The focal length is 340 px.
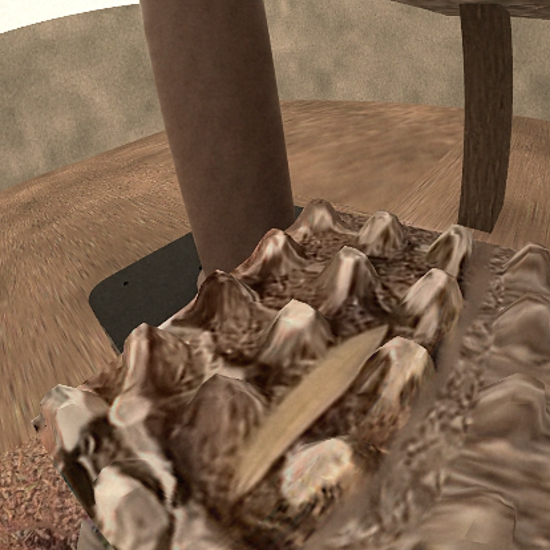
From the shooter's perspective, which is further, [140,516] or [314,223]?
[314,223]

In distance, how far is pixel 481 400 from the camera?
100mm

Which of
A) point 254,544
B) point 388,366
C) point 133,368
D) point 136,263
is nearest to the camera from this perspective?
point 254,544

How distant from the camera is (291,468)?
96mm

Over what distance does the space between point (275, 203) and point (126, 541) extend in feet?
1.302

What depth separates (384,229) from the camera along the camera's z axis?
7.49 inches

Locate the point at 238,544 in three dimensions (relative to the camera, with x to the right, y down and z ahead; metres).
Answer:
(-0.010, 0.080, 0.079)

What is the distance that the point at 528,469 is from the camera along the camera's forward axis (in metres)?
0.079

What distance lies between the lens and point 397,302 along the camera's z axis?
0.157 meters

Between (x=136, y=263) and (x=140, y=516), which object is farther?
(x=136, y=263)

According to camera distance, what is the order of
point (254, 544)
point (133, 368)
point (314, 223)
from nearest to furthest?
point (254, 544) → point (133, 368) → point (314, 223)

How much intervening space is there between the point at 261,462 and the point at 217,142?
33.9 centimetres

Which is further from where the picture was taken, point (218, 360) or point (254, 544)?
point (218, 360)

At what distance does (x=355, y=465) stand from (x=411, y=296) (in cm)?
8.8

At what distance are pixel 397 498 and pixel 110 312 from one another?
1.796 ft

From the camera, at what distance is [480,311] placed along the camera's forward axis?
14.1cm

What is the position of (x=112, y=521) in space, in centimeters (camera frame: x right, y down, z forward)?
(-4.9, 7.9, 8.0)

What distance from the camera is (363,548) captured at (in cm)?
7.5

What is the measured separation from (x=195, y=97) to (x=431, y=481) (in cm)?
37.9

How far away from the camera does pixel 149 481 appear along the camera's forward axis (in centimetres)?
8.9

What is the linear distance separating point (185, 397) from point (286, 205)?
14.03 inches

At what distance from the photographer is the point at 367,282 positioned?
0.165 metres

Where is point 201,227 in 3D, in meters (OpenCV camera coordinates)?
(-0.098, -0.061, 0.443)
